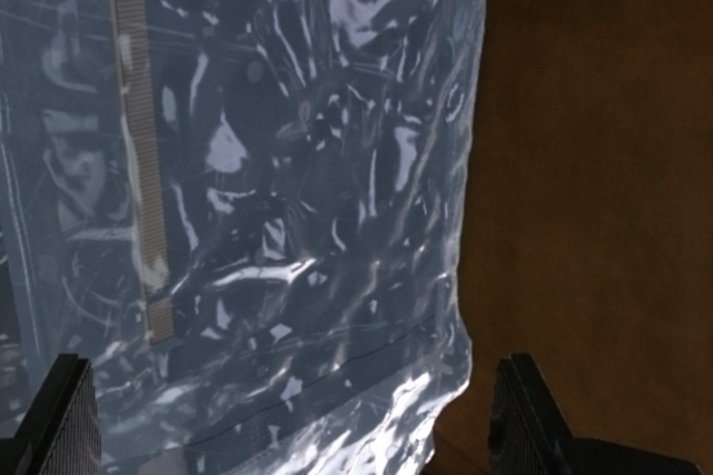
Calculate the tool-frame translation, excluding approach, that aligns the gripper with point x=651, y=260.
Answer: Move the gripper 9.8 cm right and 1.9 cm down.
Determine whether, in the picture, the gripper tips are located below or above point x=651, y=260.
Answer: In the picture, the gripper tips are below point x=651, y=260.
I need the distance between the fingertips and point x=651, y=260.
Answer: Looks like 13.8 cm.
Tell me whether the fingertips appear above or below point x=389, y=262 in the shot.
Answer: The fingertips appear below point x=389, y=262 in the shot.
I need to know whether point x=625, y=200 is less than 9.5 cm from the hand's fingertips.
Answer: No
